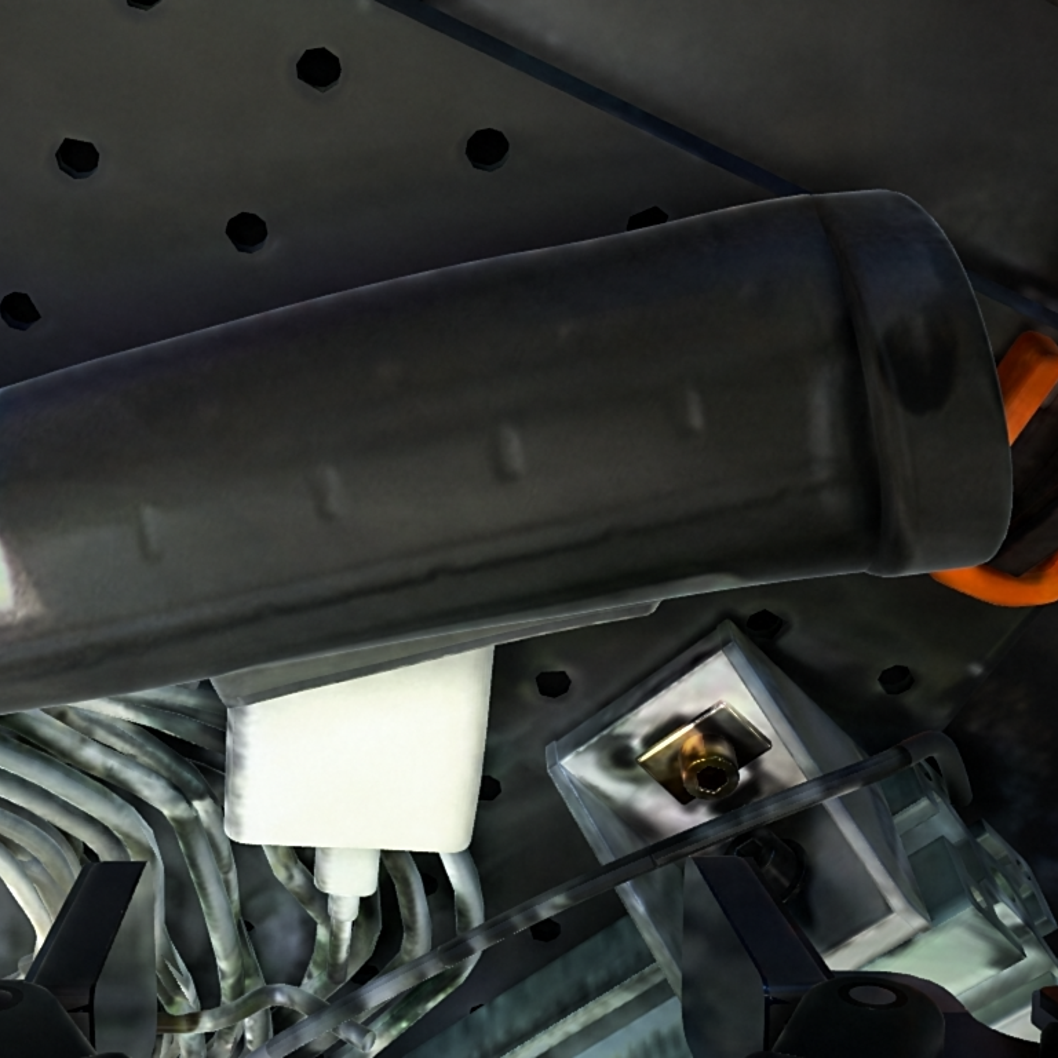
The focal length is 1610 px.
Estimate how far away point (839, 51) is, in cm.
22.4
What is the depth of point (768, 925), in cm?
16.0
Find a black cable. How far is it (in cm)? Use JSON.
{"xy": [763, 814], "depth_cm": 24.0}
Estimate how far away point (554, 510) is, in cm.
19.6
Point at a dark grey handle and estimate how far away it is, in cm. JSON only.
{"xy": [649, 401], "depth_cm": 19.3}
